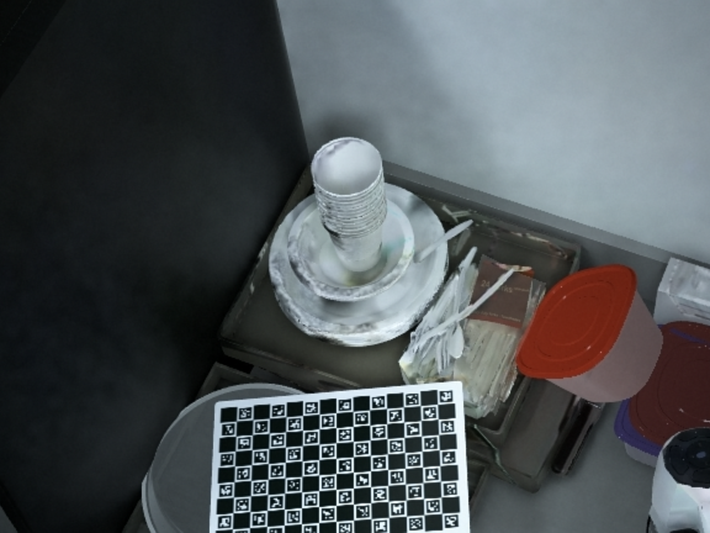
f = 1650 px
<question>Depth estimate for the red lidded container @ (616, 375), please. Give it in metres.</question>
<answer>The red lidded container @ (616, 375) is at a depth of 1.90 m.</answer>
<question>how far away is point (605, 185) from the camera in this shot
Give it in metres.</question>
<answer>Point (605, 185) has a depth from the camera of 1.98 m.</answer>
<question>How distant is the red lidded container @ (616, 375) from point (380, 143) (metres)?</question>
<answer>The actual distance between point (380, 143) and the red lidded container @ (616, 375) is close to 0.45 m.</answer>
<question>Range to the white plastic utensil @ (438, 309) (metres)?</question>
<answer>The camera depth at the white plastic utensil @ (438, 309) is 2.02 m.</answer>
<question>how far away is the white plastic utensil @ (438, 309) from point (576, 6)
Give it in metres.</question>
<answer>As the crow flies, point (576, 6) to the white plastic utensil @ (438, 309) is 0.45 m.</answer>
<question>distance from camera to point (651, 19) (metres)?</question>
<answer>Along the camera's viewing axis, point (651, 19) is 1.69 m out.</answer>
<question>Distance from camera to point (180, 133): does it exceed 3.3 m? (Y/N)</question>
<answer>N</answer>
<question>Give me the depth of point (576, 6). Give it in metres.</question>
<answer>The camera is separated from point (576, 6) by 1.73 m.</answer>
